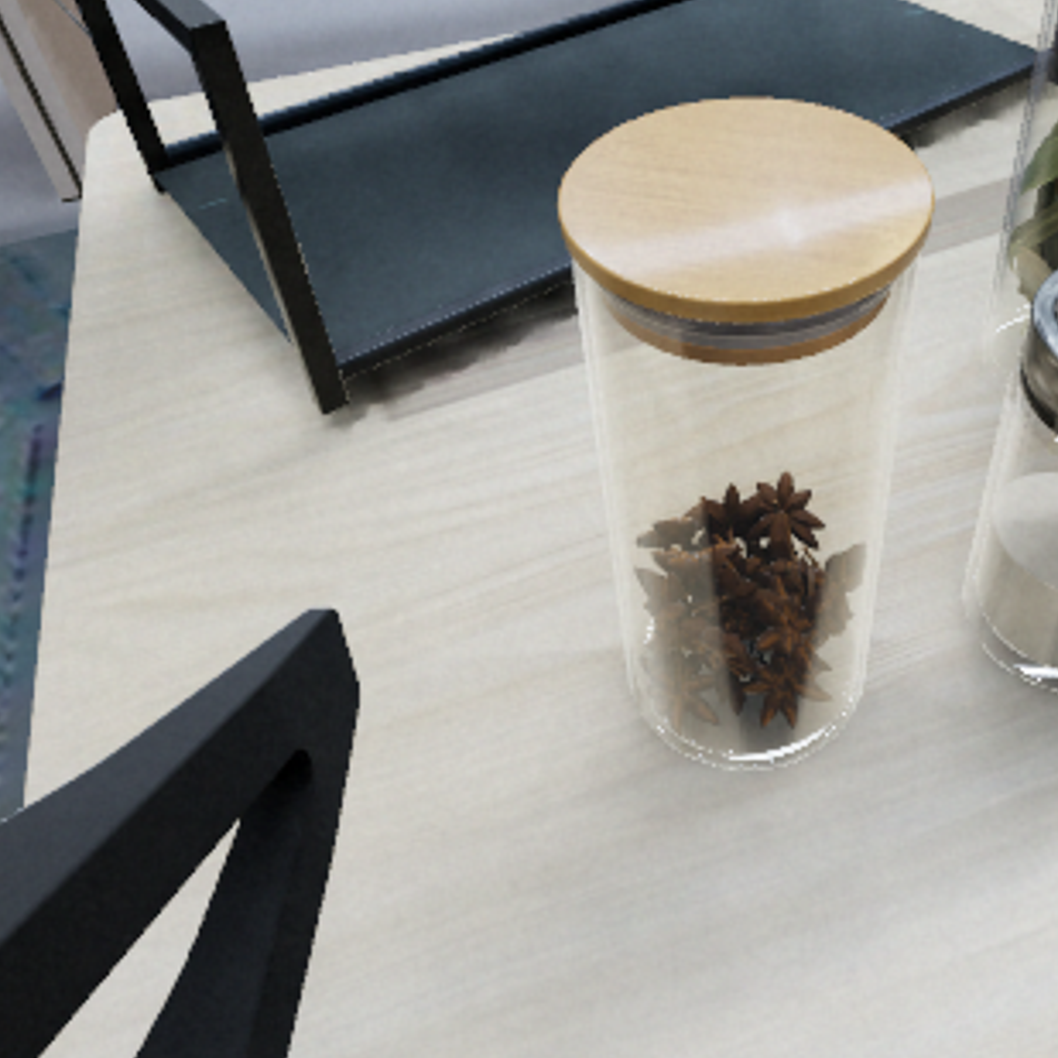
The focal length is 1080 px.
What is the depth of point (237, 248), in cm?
43.9
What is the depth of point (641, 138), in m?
0.211
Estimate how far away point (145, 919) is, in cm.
7.9
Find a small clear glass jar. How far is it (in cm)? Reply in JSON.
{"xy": [1056, 566], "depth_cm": 26.1}
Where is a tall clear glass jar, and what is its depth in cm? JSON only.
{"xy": [751, 470], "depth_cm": 20.1}
